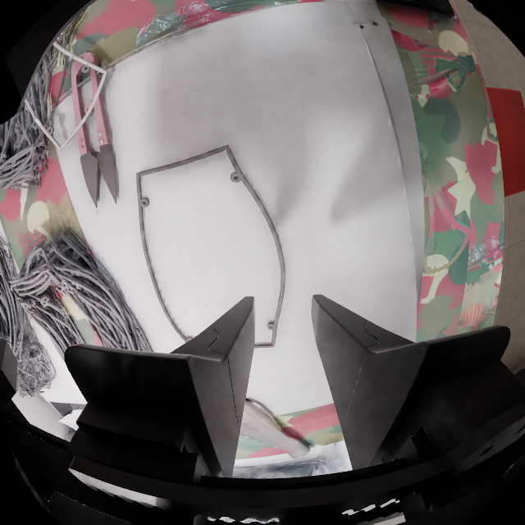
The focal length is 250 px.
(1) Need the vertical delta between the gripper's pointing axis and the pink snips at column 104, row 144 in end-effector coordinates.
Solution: 3.2 in up
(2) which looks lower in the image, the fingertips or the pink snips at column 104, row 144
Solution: the fingertips
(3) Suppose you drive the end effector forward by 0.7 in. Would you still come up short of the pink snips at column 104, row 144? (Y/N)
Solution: Y
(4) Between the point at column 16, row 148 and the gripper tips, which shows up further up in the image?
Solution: the point at column 16, row 148
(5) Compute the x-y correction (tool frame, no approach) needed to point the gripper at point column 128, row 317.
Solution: 4.1 in to the left, then 1.4 in down
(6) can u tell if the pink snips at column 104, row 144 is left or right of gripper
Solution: left
